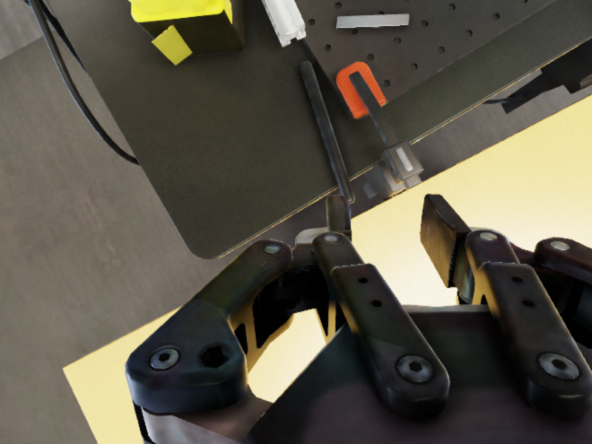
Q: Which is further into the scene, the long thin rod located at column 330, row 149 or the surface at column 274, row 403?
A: The long thin rod located at column 330, row 149, it's more distant.
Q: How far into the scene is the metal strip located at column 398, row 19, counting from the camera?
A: About 12.5 inches from the camera.
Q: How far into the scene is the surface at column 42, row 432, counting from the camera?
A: Roughly 55.8 inches.
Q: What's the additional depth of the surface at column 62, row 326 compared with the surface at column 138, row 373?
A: 52.6 inches more distance.
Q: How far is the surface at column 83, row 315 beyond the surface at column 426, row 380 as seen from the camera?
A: Close to 52.8 inches.
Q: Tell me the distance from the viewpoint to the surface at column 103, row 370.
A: 15.1 inches.
